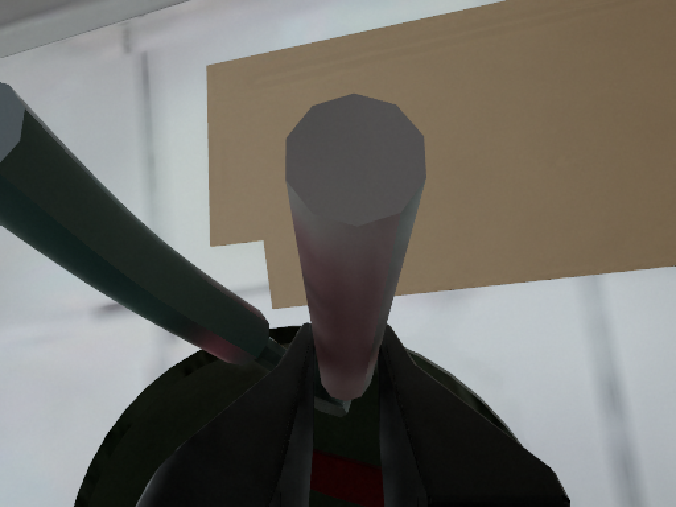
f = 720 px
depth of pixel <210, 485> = 10.8 centimeters
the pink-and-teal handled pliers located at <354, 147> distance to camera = 7.9 centimeters
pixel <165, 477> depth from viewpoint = 11.0 centimeters
